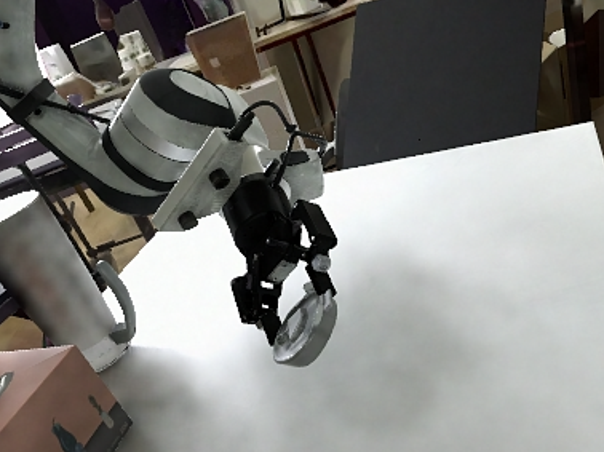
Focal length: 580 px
(1) distance camera the grey flask lid seen at 318,318
(Unit: cm)
Solution: 51.9
(2) distance camera point 173,297
(Unit: cm)
Solution: 89.3
(3) distance camera the steel jug seen at 31,240
(Unit: cm)
Solution: 70.1
(4) distance camera point 270,387
(Unit: cm)
Solution: 62.9
(5) distance camera point 293,133
(Unit: cm)
Solution: 61.8
(6) distance camera point 491,331
(Unit: cm)
Solution: 58.2
(7) I want the one farther from the camera, point 529,152 or point 449,248.
Solution: point 529,152
(8) Check whether the distance from the camera to point 192,443 is below 30cm.
Solution: No.
